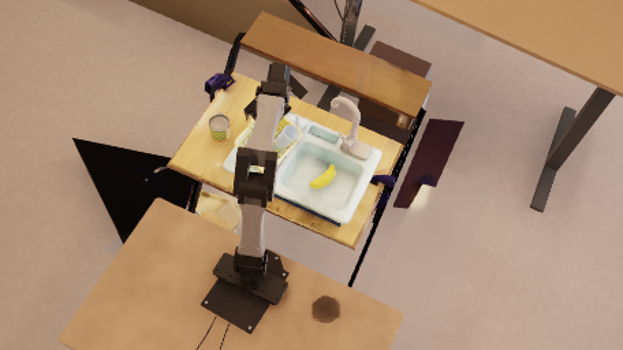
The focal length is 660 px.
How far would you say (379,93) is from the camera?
202.1 cm

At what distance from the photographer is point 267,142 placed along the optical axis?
1477 millimetres

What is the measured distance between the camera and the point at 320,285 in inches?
71.19

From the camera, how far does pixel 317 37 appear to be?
2117 millimetres

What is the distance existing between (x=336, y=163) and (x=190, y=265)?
508mm

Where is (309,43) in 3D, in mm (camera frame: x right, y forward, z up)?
(-6, 2103, 420)

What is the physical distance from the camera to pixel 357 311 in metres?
1.778

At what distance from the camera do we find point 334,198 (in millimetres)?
1886

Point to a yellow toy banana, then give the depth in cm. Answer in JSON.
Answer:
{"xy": [317, 183], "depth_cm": 187.9}

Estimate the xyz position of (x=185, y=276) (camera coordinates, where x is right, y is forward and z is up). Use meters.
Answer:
(-0.344, 1.794, -0.277)

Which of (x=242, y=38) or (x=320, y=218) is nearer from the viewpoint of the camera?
(x=320, y=218)

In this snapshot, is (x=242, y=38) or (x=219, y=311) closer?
(x=219, y=311)

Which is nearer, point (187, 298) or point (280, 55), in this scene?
point (187, 298)

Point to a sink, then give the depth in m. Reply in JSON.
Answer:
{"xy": [349, 168], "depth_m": 1.916}

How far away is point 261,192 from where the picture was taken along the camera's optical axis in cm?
147.9

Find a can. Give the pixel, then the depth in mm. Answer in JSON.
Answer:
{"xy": [219, 125], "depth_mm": 1958}

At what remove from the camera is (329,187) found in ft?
6.247

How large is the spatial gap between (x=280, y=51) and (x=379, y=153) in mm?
472

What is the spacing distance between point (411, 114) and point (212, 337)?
2.858 feet

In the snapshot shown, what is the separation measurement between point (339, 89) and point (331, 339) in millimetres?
1548
